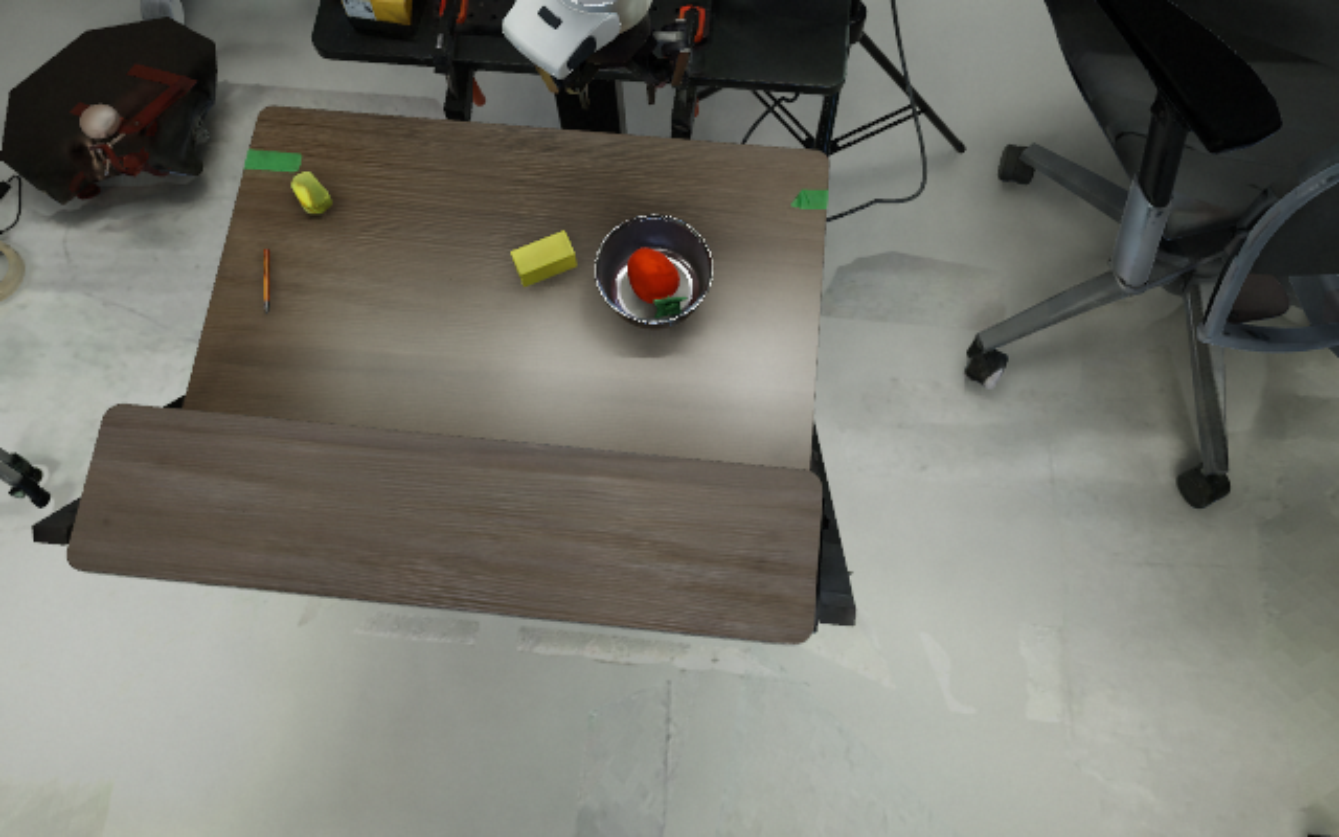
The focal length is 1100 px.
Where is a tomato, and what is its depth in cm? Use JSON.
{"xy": [643, 273], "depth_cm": 109.5}
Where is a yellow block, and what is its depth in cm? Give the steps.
Location: (536, 266)
Edges: (516, 269), (572, 247)
Size in pixels = √((572 - 516)² + (269 - 247)²) = 60 px
Actual size ≈ 6.1 cm
Distance from the camera = focal length · actual size / size in pixels = 1100 · 6.1 / 60 = 111.8 cm
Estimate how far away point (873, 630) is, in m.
1.72
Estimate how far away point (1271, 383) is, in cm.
184.2
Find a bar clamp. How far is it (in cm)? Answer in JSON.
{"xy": [442, 51], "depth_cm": 117.5}
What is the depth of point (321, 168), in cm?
118.7
